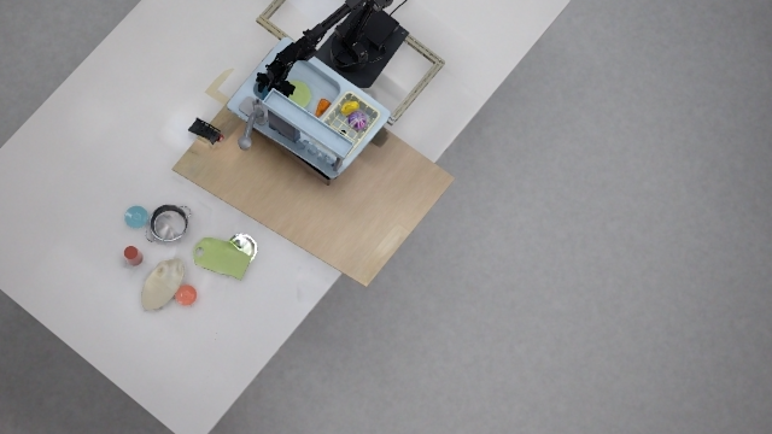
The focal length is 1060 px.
Query: Jaw opening for the cream oval toy near column 158, row 292?
A: 0.14 meters B: 0.08 meters C: 0.05 meters
Result: B
Query: I'd like the real length of the cream oval toy near column 158, row 292, please.
A: 0.07 meters B: 0.31 meters C: 0.04 meters D: 0.15 meters
Result: D
Query: Before the grasp: does the flat green slab near column 230, row 258 fit within a 0.05 meters grip aperture?
A: No B: Yes
Result: A
Query: Along its longest axis, how long is the flat green slab near column 230, row 258?
A: 0.02 meters B: 0.07 meters C: 0.14 meters D: 0.04 meters
Result: C
Query: Please compute the straight-line distance between the flat green slab near column 230, row 258 and the silver metal pot near column 165, row 223.
A: 0.19 meters B: 0.11 meters C: 0.07 meters D: 0.04 meters
Result: A
Query: How much jaw opening does the silver metal pot near column 165, row 223 require?
A: 0.09 meters B: 0.05 meters
Result: A
